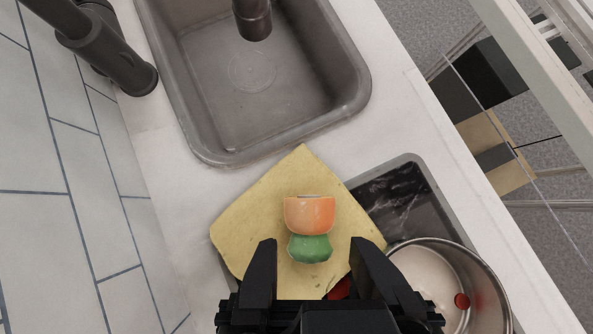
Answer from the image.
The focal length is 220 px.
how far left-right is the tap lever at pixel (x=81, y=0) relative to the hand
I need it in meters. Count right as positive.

-0.177

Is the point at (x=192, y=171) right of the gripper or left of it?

left

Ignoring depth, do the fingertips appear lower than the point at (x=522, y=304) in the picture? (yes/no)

No

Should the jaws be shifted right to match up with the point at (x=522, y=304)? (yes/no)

Yes

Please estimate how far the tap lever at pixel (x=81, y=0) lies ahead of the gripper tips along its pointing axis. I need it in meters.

0.089

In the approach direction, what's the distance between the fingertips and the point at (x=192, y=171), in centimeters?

7.1

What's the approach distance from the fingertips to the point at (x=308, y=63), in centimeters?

20.1

